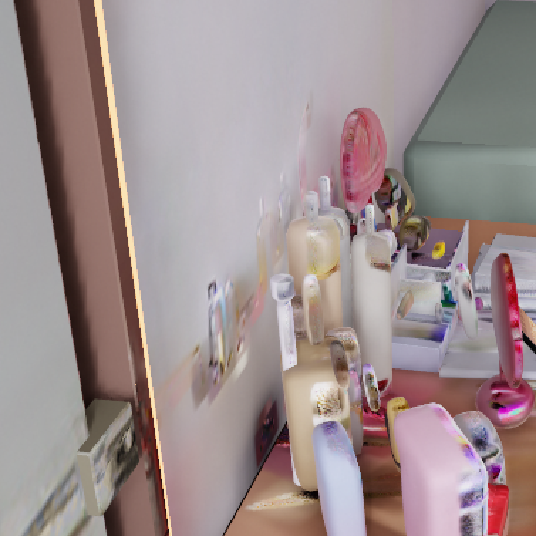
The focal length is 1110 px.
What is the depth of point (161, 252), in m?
1.207
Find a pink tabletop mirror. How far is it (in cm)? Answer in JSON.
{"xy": [501, 401], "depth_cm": 166.9}
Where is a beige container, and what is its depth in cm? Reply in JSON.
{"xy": [309, 384], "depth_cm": 139.7}
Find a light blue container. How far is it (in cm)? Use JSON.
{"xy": [346, 528], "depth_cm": 136.1}
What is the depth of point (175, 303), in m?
1.261
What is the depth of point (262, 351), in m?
1.603
